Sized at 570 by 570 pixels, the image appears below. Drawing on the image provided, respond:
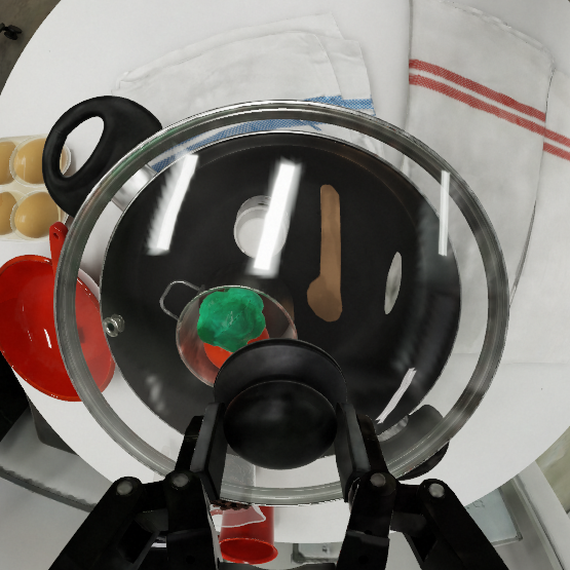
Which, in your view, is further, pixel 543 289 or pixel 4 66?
pixel 4 66

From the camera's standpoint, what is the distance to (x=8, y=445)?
0.81 meters

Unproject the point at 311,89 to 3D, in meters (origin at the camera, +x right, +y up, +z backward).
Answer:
(0.021, 0.157, -0.246)

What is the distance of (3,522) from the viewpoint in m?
0.56

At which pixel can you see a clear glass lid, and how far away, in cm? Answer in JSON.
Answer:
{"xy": [159, 290], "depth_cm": 13.1}

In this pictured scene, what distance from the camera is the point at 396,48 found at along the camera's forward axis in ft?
0.78

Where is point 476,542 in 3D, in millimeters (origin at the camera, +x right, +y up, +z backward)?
(54, -70, -66)

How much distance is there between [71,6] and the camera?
8.25 inches

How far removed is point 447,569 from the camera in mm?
66

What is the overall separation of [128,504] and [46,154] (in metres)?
0.19

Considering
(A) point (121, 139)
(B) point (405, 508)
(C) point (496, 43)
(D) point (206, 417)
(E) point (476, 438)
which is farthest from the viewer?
(E) point (476, 438)

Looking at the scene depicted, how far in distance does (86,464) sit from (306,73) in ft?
3.87

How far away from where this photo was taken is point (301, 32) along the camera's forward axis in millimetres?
228

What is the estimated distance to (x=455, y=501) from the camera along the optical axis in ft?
0.26

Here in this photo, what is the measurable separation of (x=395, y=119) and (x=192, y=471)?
0.945ft

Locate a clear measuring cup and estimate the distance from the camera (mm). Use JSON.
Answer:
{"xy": [218, 515], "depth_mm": 342}

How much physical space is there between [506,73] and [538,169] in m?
0.10

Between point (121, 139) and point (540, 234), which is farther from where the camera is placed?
point (540, 234)

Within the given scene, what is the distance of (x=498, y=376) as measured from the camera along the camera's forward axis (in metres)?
0.36
